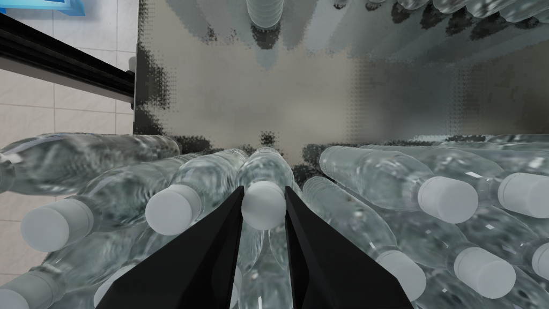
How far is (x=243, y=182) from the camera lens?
5.28 inches

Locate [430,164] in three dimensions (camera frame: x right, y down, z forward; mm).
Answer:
(150, 10, 165)

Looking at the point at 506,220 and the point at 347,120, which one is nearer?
the point at 506,220

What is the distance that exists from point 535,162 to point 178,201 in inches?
12.18

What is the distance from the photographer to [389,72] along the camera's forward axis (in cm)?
30.8

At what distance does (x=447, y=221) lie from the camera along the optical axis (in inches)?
4.30

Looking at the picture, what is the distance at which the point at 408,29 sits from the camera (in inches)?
11.91

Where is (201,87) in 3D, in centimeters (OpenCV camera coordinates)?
(-12.7, -11.6, 29.8)

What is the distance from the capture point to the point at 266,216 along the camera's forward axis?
105 millimetres

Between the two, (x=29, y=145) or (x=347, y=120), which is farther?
(x=347, y=120)

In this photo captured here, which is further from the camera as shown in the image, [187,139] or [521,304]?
[187,139]

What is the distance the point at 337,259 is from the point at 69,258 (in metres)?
0.20

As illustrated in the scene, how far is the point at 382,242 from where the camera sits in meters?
0.14

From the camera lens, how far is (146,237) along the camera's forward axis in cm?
14.0

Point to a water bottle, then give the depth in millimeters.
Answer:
[373,170], 157 millimeters

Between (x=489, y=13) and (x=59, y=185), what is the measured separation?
612mm

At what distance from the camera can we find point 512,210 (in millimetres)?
121

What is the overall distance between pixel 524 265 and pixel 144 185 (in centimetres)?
31.5
